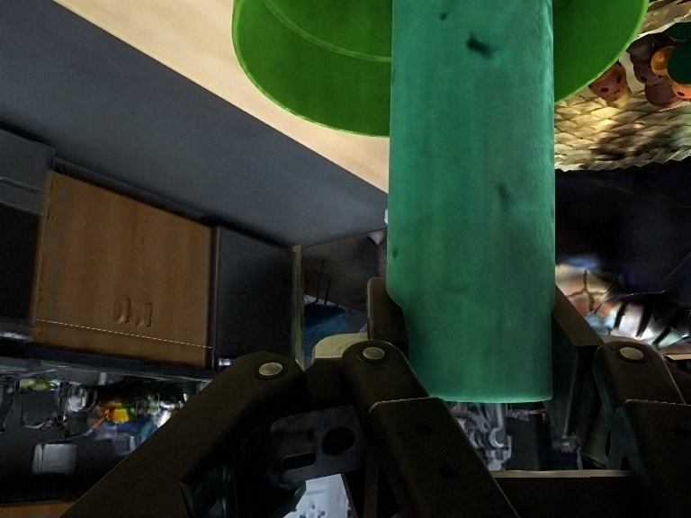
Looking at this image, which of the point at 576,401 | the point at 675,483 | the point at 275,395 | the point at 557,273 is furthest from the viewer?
the point at 557,273

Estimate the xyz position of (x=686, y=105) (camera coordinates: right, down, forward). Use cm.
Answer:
(23.0, -10.4, 44.4)

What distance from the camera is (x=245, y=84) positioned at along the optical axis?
0.434 meters

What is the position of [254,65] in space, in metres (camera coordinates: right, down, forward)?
(-0.022, -0.046, 0.156)

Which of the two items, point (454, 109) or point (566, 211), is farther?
point (566, 211)

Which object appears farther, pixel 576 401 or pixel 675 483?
pixel 576 401

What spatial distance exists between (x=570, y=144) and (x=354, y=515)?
404 mm

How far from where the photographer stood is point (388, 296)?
0.489ft

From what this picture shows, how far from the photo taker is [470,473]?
0.269 feet

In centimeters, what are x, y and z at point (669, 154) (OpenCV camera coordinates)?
(22.3, -7.2, 45.1)

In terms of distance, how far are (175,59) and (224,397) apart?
1.124 ft

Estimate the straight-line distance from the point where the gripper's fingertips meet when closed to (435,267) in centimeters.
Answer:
3.1

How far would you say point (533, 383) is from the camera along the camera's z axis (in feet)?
0.446

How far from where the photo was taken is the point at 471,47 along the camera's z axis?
141 mm

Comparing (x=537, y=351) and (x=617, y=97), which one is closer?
(x=537, y=351)

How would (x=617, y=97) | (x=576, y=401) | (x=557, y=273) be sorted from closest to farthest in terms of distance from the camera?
(x=576, y=401) → (x=617, y=97) → (x=557, y=273)

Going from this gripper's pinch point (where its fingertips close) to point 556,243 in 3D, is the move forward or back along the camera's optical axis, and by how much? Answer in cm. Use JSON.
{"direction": "forward", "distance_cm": 35.5}

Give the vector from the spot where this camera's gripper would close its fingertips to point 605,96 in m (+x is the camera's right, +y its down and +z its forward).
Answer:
(0.138, -0.117, 0.254)

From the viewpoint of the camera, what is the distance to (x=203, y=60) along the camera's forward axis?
0.406 m

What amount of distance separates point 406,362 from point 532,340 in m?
0.035

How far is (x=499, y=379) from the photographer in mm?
133

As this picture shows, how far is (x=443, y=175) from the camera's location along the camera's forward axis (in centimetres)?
14.0

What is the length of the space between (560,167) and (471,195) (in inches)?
13.84

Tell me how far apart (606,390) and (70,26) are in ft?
6.735

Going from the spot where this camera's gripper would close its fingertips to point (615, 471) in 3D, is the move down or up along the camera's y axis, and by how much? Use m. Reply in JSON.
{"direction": "down", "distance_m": 0.017}

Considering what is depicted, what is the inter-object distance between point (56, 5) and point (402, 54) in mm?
1919

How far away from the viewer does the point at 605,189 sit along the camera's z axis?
53.2cm
